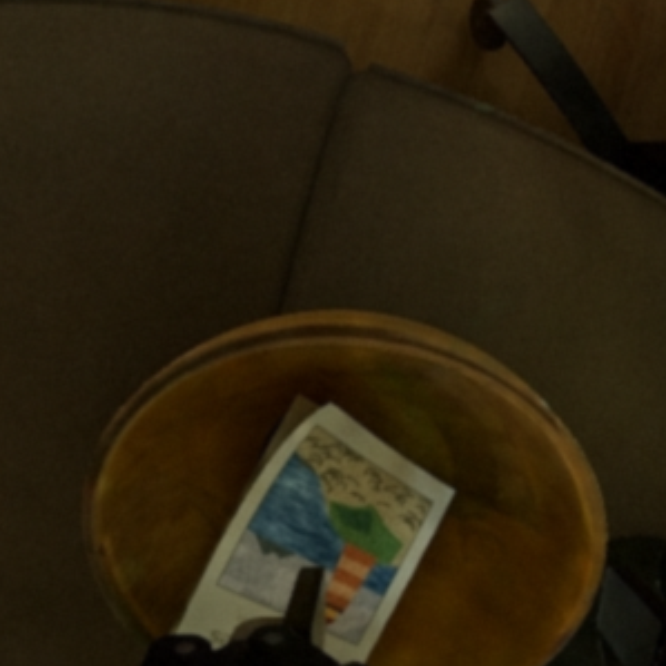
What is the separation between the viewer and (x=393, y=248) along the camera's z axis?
0.34 meters

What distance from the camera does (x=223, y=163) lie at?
313 millimetres

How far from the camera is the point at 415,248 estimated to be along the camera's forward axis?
1.105 feet

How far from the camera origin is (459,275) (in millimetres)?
341

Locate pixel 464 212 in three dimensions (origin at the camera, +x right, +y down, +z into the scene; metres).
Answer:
(0.080, -0.078, 0.334)

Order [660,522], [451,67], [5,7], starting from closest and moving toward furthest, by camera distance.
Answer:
[5,7] < [660,522] < [451,67]

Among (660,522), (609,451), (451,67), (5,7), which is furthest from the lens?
(451,67)

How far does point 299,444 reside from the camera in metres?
0.30

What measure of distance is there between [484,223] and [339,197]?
91mm

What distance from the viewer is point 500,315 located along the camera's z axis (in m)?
0.35

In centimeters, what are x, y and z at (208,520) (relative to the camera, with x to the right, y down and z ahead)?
(-8.8, 12.5, 35.4)

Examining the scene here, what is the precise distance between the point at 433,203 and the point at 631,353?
19.0 cm

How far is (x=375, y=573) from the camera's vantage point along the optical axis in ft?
1.03

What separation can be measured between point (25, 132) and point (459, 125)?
25.9cm

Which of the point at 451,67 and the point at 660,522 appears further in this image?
the point at 451,67

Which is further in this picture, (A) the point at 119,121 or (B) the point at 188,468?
(B) the point at 188,468

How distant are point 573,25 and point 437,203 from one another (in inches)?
26.42

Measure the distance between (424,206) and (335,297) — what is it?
7.9 cm

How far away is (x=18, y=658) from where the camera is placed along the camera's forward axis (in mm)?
370

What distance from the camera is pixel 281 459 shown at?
294mm

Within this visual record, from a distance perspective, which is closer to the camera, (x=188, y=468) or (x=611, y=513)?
(x=188, y=468)

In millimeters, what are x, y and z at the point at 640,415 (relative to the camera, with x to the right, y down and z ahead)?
(247, 55, 388)

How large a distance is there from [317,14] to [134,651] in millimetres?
797
